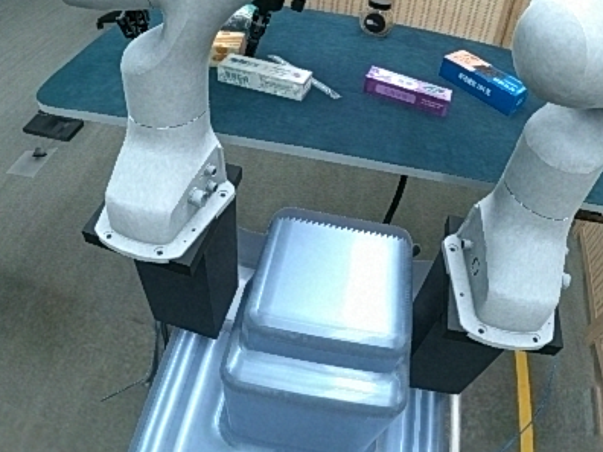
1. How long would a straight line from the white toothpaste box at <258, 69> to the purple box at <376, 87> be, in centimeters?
25.4 centimetres.
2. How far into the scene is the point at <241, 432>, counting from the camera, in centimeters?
69.4 centimetres.
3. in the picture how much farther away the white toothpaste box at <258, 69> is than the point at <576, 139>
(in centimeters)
45.1 centimetres.
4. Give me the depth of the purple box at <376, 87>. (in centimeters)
88.1 centimetres.
